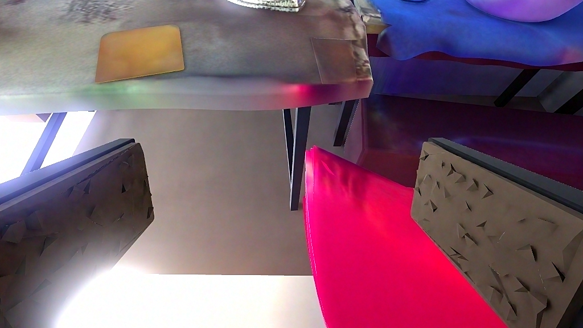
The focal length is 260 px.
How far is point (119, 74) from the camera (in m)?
0.482
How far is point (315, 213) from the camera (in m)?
0.427
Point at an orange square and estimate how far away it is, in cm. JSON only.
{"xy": [142, 61], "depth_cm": 50.3}
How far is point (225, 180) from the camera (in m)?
1.211
